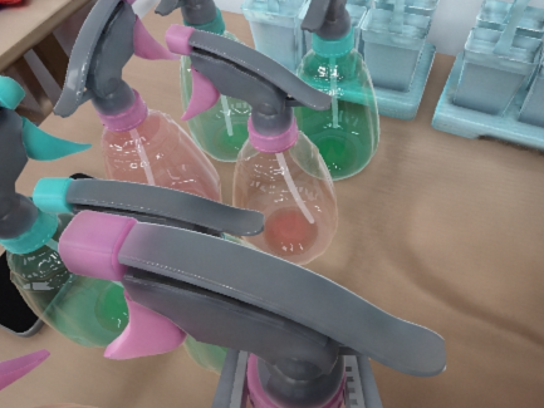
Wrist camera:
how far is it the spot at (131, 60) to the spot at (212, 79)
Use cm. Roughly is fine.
35 cm
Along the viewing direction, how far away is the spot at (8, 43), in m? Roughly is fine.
0.55 m
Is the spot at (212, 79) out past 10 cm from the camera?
yes
